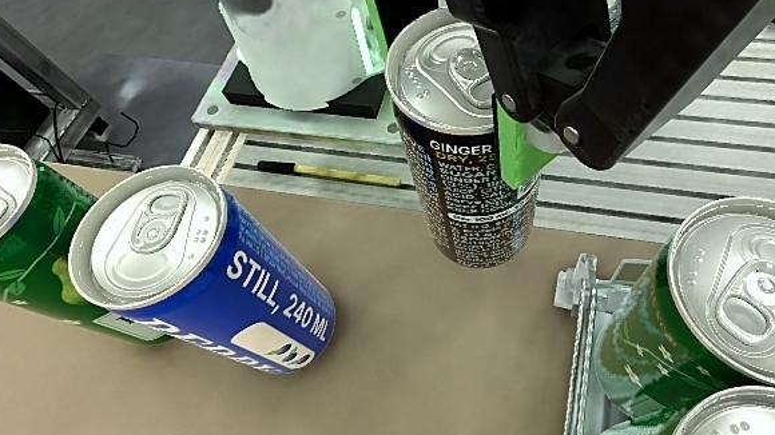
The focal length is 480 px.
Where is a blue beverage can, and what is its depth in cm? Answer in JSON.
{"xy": [202, 258], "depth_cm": 15.7}
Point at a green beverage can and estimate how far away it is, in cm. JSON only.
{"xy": [771, 303], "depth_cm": 12.7}
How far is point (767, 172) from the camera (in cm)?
45.1
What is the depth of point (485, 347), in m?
0.26
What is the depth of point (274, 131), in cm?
51.0
